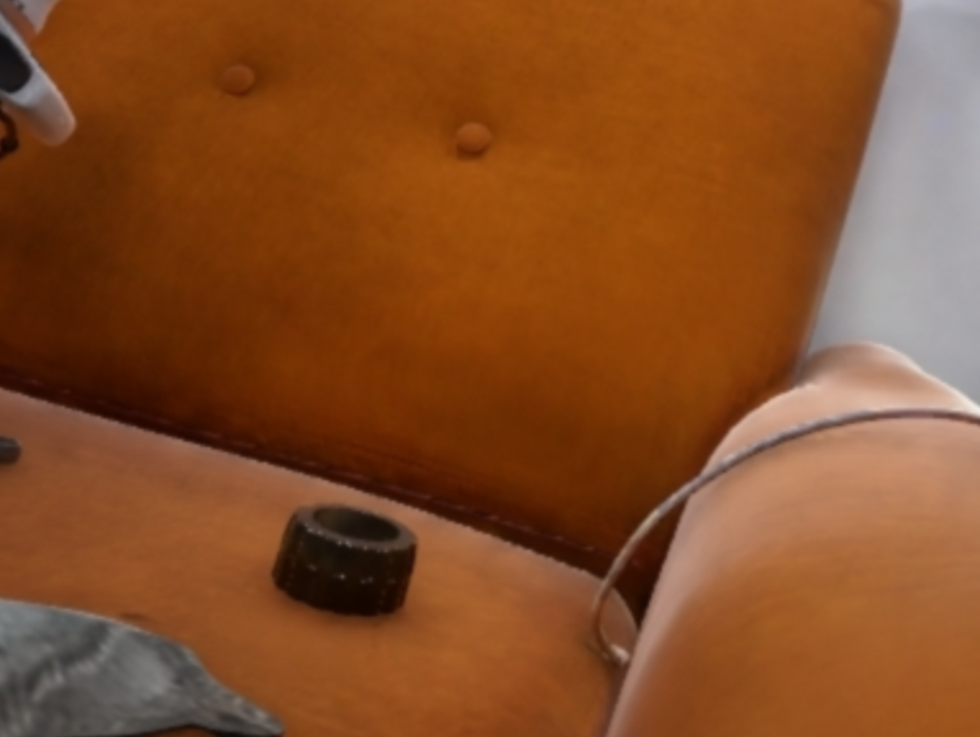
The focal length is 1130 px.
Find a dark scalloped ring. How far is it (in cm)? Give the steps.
Location: (337, 545)
Edges: (280, 543), (410, 576)
Apparent size = √((410 − 280)² + (576 − 543)²) = 134 px
Real size ≈ 5.9 cm
Distance from the camera = focal length × real size / apparent size = 1130 × 5.9 / 134 = 49.8 cm
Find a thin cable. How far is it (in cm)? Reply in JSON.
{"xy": [673, 502], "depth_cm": 52.6}
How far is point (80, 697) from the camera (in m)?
0.356
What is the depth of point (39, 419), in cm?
67.5
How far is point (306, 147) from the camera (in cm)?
74.1
